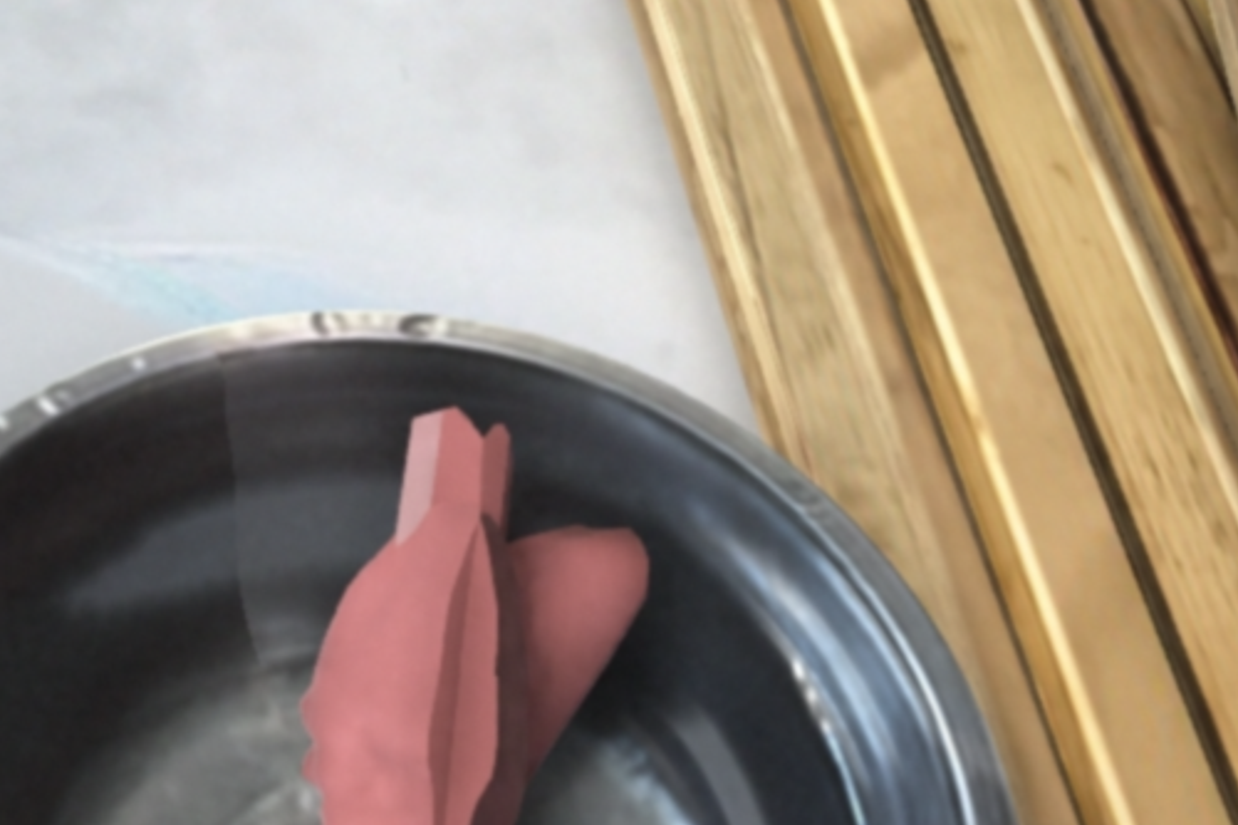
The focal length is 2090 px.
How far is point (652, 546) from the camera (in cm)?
37.4
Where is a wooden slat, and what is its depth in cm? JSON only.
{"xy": [976, 1], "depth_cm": 51.8}
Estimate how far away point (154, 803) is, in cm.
35.0
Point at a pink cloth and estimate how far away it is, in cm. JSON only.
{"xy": [409, 645], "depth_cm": 31.6}
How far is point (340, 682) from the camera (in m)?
0.322
